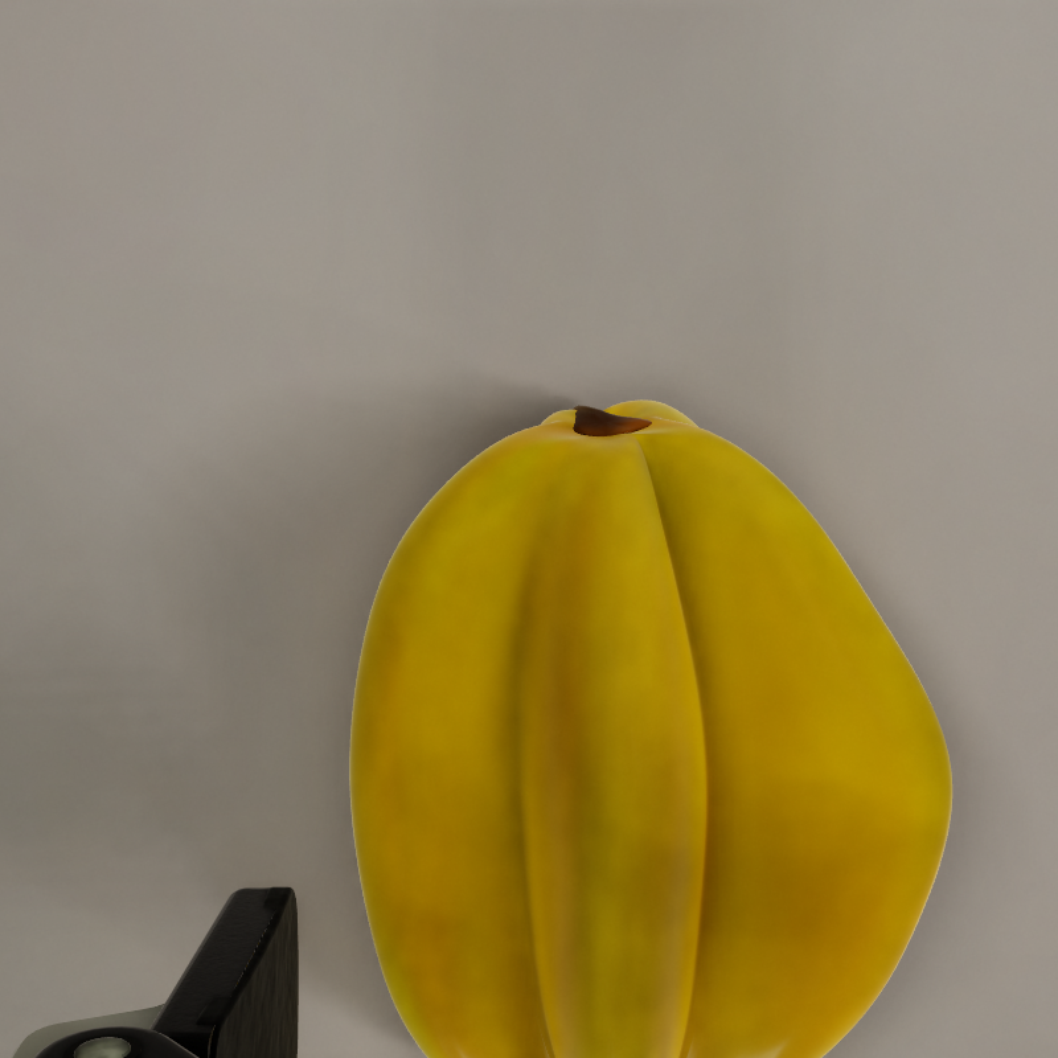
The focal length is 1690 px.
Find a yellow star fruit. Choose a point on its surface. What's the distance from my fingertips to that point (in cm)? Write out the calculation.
Where the fingertips would meet: at (687, 929), depth ≈ 19.7 cm
Yellow star fruit: at (614, 767), depth ≈ 19.0 cm
Ahead = object depth − fingertip depth = 19.0 − 19.7 = -0.7 cm
Right of the fingertips ≈ -0.9 cm
Down from the fingertips ≈ -2.0 cm
Total distance = √(ahead² + right² + down²) = √((-0.7)² + (-0.9)² + (-2.0)²) = 2.3 cm
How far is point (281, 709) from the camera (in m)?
0.261
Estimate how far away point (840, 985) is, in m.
0.223
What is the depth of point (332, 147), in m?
0.246
